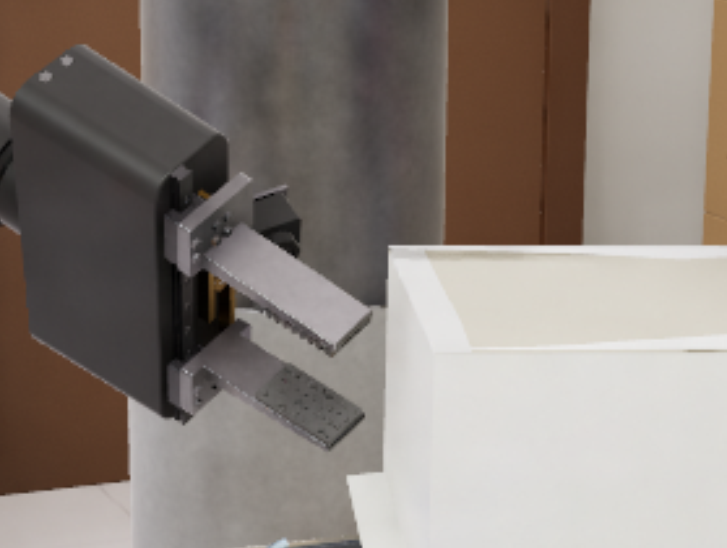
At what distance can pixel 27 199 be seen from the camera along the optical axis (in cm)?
92.7

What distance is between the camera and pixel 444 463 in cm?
78.9

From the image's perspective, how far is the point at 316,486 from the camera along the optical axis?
1.177 m

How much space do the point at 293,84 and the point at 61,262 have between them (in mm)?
235

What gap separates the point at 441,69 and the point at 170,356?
1.017 ft

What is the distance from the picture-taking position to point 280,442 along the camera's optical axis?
117.0 centimetres

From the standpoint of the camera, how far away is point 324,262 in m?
1.161

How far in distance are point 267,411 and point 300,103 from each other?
0.256 metres

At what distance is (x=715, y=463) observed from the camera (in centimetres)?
79.7

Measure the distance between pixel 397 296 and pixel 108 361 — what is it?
0.137 metres

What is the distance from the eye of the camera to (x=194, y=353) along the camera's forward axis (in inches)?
37.23

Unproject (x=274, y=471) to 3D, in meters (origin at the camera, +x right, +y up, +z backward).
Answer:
(-0.045, -0.100, -1.174)

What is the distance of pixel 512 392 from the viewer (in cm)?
78.5

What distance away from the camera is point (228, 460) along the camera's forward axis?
117.8 cm

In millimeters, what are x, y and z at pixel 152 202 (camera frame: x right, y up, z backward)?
(-79, 27, -872)

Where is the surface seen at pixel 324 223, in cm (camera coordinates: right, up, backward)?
(-1.9, 2.5, -115.7)
